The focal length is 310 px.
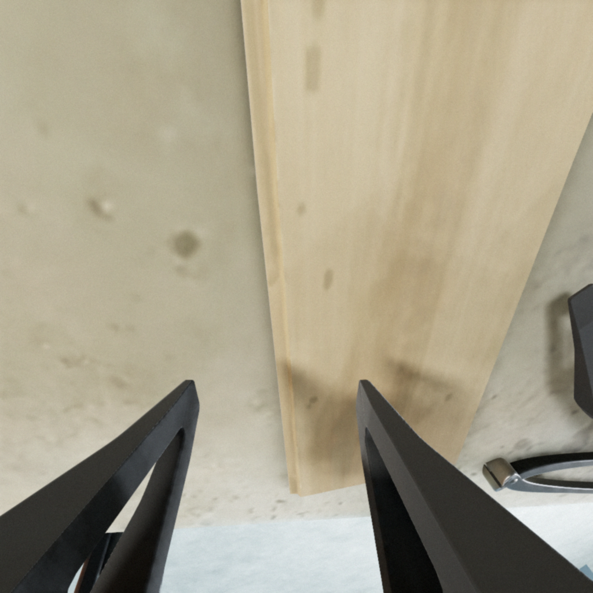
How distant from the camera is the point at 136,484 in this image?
2.79 inches

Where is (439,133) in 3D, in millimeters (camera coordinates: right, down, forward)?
(59, -68, 130)

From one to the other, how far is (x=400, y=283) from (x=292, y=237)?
64 millimetres

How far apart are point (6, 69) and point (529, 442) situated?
0.43 meters

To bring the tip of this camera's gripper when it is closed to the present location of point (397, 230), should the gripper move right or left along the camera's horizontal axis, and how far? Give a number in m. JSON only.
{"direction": "right", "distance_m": 0.055}

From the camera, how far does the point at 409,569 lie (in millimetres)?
79

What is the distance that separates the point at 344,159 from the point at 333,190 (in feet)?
0.04

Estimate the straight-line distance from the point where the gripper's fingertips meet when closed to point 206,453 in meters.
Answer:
0.15

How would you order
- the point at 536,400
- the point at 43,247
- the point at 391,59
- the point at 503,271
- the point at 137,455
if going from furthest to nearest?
the point at 536,400 > the point at 503,271 > the point at 43,247 > the point at 391,59 > the point at 137,455

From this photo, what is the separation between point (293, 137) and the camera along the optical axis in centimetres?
12.2

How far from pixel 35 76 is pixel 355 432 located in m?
0.25

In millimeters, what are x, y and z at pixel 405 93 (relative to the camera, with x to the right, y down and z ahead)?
(42, -78, 120)

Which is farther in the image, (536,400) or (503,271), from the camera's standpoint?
(536,400)

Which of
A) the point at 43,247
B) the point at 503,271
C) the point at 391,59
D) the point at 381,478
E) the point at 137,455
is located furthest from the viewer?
the point at 503,271

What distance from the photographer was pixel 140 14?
4.15 inches

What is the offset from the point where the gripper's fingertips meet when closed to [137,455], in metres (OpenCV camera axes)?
(-0.029, 0.002, -0.039)

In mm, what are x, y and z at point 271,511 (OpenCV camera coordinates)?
(-22, 195, 283)

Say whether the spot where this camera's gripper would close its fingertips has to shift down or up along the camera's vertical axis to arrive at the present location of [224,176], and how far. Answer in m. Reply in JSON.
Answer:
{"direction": "up", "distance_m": 0.085}

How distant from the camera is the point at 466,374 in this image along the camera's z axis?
8.33 inches

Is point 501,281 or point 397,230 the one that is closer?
point 397,230

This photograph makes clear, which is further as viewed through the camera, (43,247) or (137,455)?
(43,247)

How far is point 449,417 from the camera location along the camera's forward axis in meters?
0.23

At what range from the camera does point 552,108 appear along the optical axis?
13.2 cm

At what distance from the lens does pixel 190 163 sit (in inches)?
5.13

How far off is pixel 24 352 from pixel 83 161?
0.352 ft

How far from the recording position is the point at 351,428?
0.22 metres

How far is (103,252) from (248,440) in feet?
0.52
